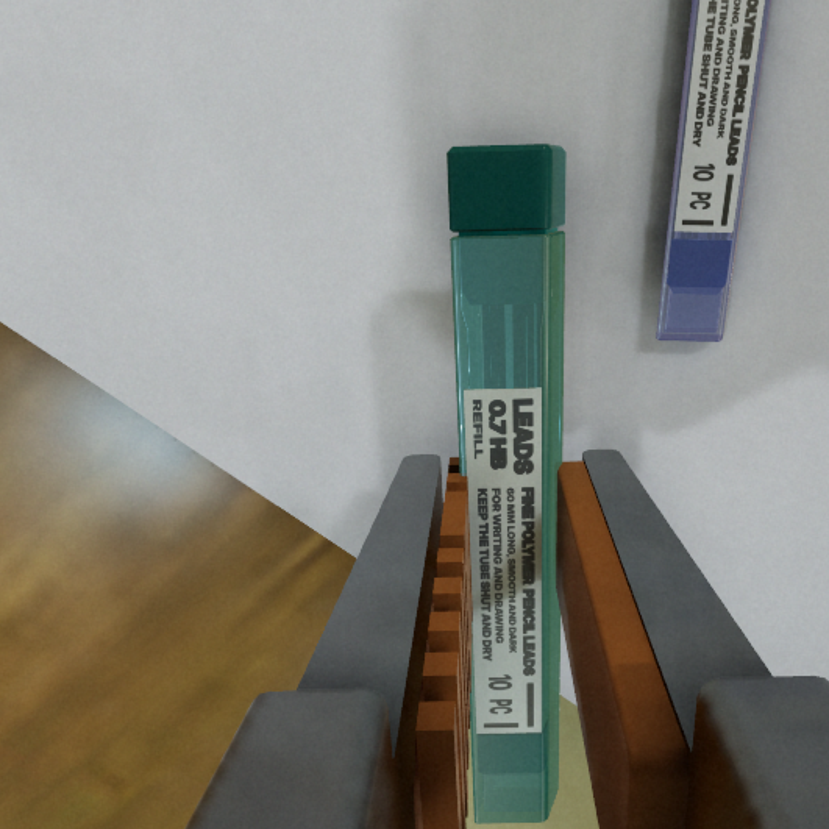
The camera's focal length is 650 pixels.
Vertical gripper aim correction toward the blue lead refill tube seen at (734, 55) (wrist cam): Up.
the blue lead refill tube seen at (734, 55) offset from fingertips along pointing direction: 19 millimetres.
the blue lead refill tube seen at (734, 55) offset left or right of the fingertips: Right 26 millimetres.
